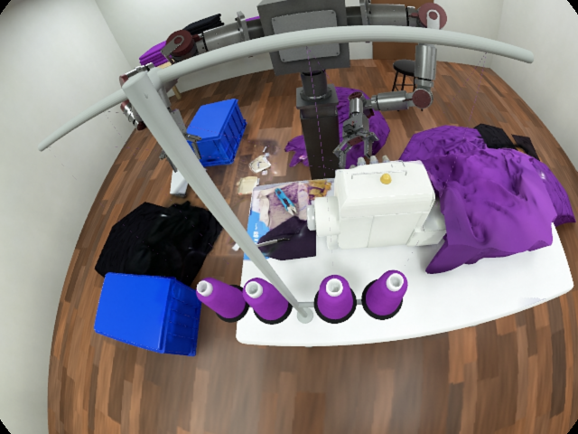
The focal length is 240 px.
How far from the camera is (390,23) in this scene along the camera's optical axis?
1.855 feet

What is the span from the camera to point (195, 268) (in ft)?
5.012

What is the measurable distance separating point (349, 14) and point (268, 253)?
831 mm

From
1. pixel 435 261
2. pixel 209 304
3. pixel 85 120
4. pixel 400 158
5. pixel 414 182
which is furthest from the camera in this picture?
pixel 400 158

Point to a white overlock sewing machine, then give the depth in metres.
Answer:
[361, 214], 0.523 metres

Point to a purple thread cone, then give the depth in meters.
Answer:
(340, 299), 0.352 meters

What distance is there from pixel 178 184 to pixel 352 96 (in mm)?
1753

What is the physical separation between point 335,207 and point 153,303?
3.684 ft

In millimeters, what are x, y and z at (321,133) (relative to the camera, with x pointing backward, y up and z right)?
(-1007, 362, 139)

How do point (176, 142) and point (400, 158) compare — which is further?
point (400, 158)

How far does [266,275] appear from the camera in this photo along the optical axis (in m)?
0.289

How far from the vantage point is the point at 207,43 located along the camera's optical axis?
2.104ft

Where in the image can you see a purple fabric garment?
(482,221)

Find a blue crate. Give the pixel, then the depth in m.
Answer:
(174,322), 1.151 m

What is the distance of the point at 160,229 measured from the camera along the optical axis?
5.293 feet

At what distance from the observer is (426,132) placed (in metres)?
1.716

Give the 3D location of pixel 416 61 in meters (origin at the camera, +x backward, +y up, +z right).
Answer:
(-0.662, 0.558, 0.458)

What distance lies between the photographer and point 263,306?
1.264 feet

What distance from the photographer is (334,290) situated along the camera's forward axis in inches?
14.07

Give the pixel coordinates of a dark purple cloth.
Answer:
(304, 246)

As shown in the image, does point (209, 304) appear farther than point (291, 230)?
No

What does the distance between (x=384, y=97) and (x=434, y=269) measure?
61.1 centimetres

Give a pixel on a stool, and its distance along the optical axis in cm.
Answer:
(408, 64), 174.9 cm
